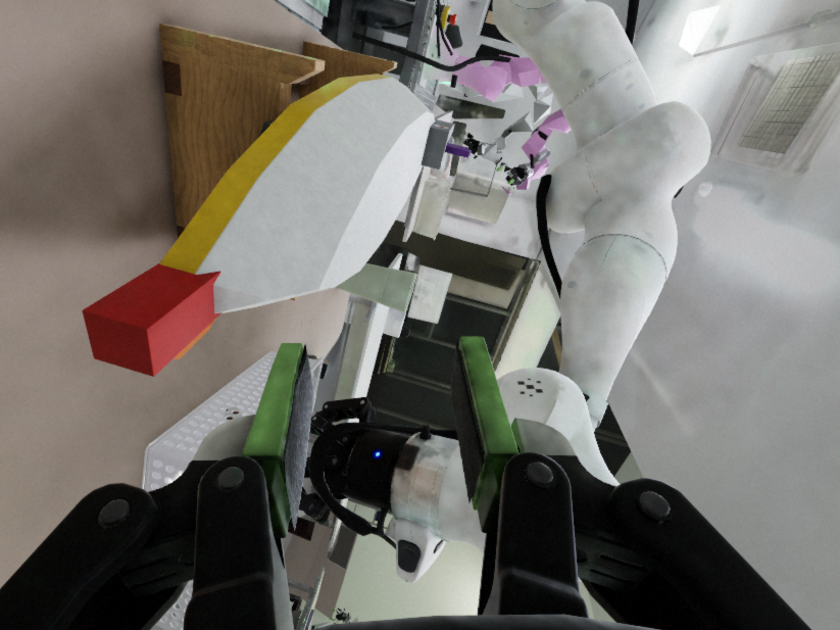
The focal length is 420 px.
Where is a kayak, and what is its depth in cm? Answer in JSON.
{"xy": [345, 181], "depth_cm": 22.7}
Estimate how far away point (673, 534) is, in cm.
7.0
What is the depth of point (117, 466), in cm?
33.1
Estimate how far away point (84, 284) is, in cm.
24.9
